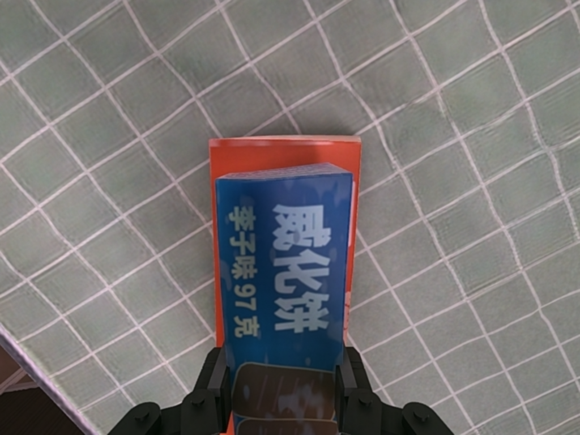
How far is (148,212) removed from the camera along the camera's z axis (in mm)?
226

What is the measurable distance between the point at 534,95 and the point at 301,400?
0.783ft

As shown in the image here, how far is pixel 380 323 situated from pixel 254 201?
7.02 inches

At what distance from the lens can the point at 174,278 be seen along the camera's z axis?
23.7 cm

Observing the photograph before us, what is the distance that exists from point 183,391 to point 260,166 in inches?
8.15

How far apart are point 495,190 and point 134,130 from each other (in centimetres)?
25.8

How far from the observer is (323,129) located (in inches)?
8.37

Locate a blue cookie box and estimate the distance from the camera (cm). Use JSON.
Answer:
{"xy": [273, 305], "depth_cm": 12.8}

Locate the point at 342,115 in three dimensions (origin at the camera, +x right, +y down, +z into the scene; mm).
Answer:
(36, -69, 211)

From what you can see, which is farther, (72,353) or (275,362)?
(72,353)

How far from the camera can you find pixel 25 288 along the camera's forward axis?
23.9 cm

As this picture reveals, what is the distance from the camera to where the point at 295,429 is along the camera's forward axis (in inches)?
5.58

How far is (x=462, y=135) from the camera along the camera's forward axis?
0.215 m

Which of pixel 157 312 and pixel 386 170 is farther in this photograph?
pixel 157 312

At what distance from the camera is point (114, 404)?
26.3 centimetres

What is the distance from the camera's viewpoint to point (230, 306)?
128 millimetres

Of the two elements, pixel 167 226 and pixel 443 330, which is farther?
pixel 443 330

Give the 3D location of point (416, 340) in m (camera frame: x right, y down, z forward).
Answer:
(0.102, 0.099, 0.251)
